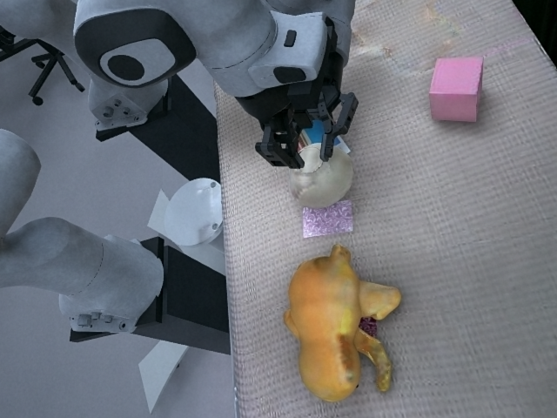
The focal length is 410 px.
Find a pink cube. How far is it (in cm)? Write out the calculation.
Location: (448, 81)
Opposite edges: (453, 120), (457, 57)
Size in pixels = sqrt((457 - 453)^2 + (120 - 57)^2) = 63 px
True size: about 10.0 cm
Depth = focal length * true size / size in pixels = 410 * 10.0 / 63 = 65.1 cm
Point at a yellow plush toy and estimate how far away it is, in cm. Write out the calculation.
Location: (329, 331)
Opposite edges: (330, 401), (349, 251)
Size in pixels = sqrt((349 - 330)^2 + (401 - 251)^2) = 151 px
True size: about 20.2 cm
Depth = focal length * true size / size in pixels = 410 * 20.2 / 151 = 54.8 cm
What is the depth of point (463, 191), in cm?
64.0
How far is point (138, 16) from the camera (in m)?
0.347
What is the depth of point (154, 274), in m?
0.769
